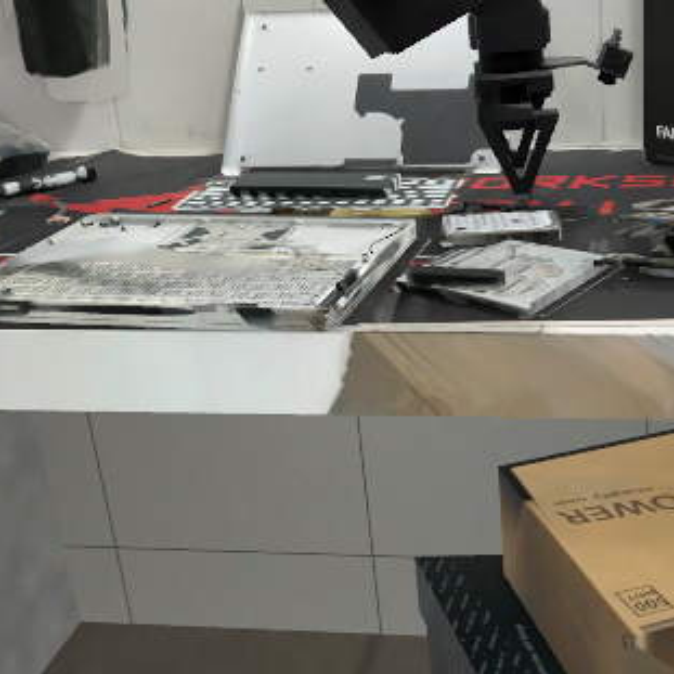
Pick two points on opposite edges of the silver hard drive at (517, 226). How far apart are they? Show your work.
True size: about 10.8 cm
Edge pixels: (442, 230), (561, 224)
Apparent size = sqrt((561 - 442)^2 + (230 - 224)^2) = 119 px
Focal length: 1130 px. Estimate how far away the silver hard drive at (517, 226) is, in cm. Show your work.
Distance from the camera = focal length * true size / apparent size = 1130 * 10.8 / 119 = 102.6 cm
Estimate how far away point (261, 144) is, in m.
1.315
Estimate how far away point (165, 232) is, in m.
1.054
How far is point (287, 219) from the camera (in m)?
1.062
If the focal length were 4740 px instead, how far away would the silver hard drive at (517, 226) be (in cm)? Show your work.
Distance from the camera = focal length * true size / apparent size = 4740 * 10.8 / 119 = 430.2 cm
